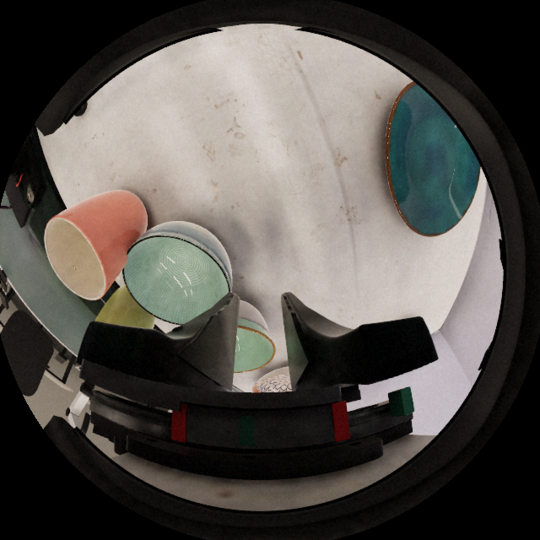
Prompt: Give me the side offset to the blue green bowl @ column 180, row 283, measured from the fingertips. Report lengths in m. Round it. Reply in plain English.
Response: Close to 0.10 metres to the left.

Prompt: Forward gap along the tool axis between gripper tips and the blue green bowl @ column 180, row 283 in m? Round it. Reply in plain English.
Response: 0.05 metres ahead.

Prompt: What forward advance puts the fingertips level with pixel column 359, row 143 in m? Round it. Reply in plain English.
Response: 0.12 metres forward.

